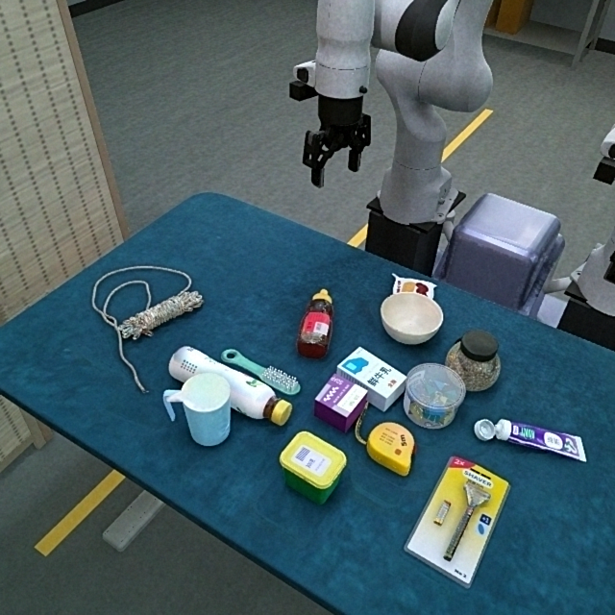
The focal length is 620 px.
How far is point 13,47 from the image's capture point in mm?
1260

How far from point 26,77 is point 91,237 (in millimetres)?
464

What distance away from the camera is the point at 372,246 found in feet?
5.14

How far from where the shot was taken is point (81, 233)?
162.4 centimetres

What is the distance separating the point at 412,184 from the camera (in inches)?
55.44

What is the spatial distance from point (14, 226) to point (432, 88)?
3.241 feet

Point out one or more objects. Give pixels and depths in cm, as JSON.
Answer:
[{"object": "light blue pitcher", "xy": [213, 421], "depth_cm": 95.4}, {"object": "honey bottle", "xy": [323, 314], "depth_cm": 117.3}, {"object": "clear round tub", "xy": [441, 420], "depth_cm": 102.6}, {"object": "razor pack", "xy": [469, 504], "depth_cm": 92.3}, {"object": "beige bowl", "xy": [416, 320], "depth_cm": 121.9}]

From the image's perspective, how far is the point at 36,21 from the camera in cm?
128.0

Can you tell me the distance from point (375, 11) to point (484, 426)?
27.22 inches

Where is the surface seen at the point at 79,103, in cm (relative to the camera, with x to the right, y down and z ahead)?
(-53.7, -48.0, 145.2)

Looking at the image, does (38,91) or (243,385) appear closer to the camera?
(243,385)

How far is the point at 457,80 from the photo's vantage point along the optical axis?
1213mm

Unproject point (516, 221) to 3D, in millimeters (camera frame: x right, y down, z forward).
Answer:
(489, -201, 1445)

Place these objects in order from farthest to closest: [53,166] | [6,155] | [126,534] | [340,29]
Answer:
[126,534] → [53,166] → [6,155] → [340,29]

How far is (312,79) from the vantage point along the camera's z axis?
100.2cm

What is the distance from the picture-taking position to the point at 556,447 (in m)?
1.01

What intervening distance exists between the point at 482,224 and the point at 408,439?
64.7 cm

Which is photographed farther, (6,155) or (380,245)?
(380,245)
